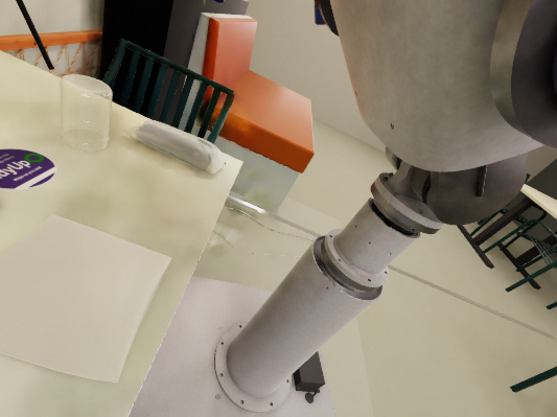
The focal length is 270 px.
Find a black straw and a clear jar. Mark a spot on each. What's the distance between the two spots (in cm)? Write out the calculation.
Black straw: pixel (41, 47), depth ≈ 61.4 cm
Clear jar: pixel (95, 96), depth ≈ 55.0 cm
Gap across the image ≈ 20.9 cm
Depth gap = 61.4 - 55.0 = 6.4 cm
Total distance = √(gap across the image² + depth gap²) = √(20.9² + 6.4²) = 21.9 cm
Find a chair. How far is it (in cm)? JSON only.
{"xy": [202, 133], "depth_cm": 123.9}
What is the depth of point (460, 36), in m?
0.177
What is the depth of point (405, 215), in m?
0.403
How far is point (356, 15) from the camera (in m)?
0.279
